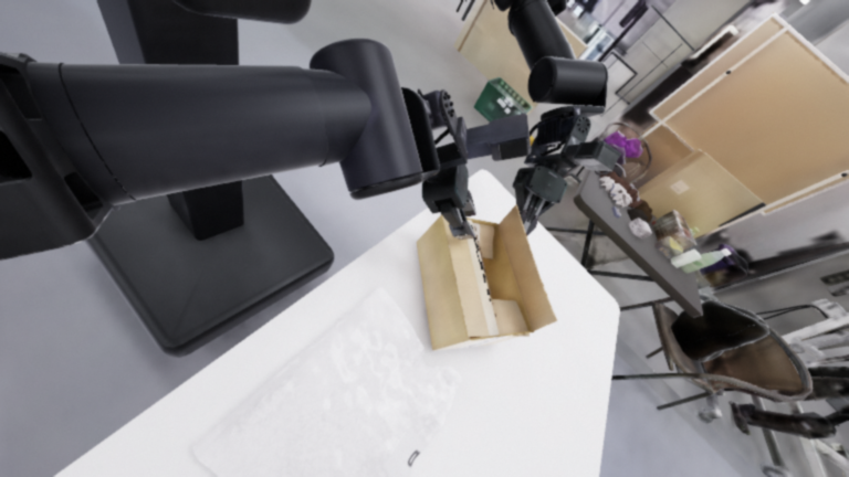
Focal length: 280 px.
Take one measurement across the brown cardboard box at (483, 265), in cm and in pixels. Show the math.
True size ≈ 23.2 cm
Edge pixels: (477, 219), (495, 343)
Apparent size = √((495 - 477)² + (343 - 219)²) = 125 px
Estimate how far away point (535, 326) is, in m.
0.457
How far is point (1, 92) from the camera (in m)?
0.105
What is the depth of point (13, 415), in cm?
71.1
